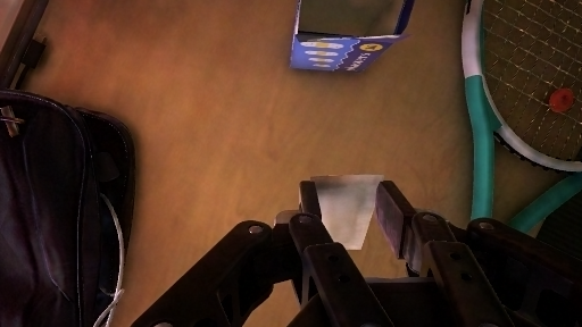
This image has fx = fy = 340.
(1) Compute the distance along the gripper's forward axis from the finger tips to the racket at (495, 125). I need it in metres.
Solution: 0.152m
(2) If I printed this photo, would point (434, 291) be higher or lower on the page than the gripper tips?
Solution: lower
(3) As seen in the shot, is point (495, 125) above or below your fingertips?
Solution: above
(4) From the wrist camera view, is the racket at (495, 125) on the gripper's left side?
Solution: nope
